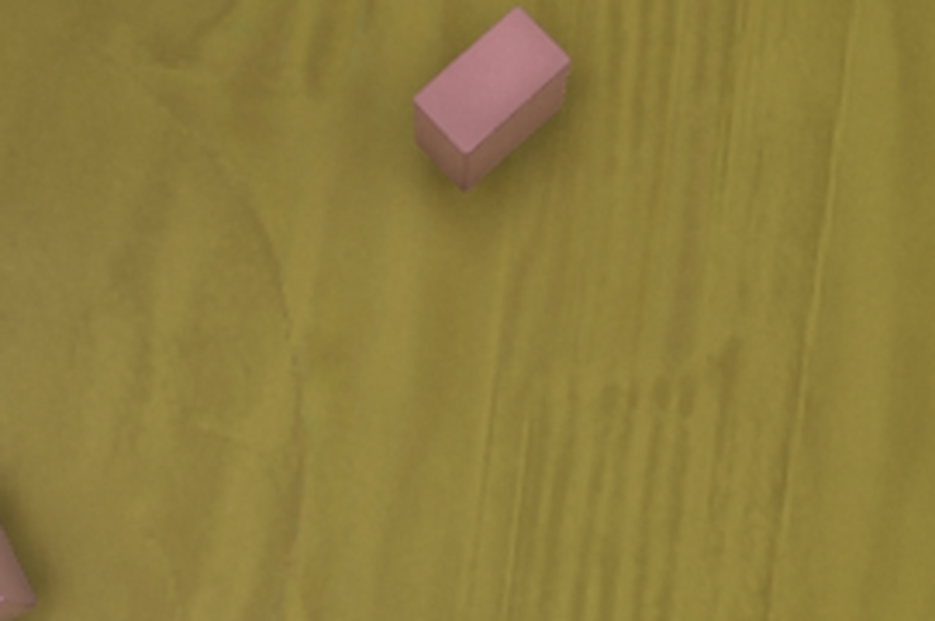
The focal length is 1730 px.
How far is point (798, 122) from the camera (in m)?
0.356
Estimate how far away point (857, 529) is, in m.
0.342
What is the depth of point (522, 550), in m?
0.343
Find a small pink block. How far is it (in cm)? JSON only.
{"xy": [474, 84], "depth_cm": 32.9}
